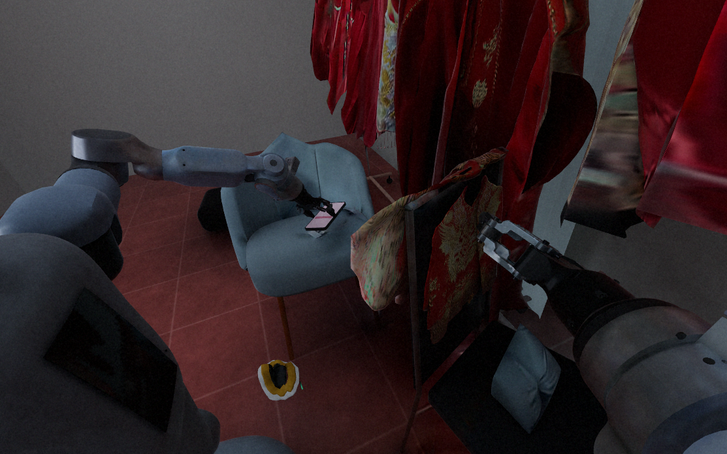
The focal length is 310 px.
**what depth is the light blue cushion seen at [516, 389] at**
about 23.8 inches

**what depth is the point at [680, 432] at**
about 5.5 inches

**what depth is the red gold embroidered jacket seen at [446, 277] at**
about 22.9 inches

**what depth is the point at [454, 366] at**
about 29.3 inches

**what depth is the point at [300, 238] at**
about 46.3 inches

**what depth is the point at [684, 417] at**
about 5.3 inches

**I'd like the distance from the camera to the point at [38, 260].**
about 10.4 inches

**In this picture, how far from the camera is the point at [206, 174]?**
about 29.0 inches

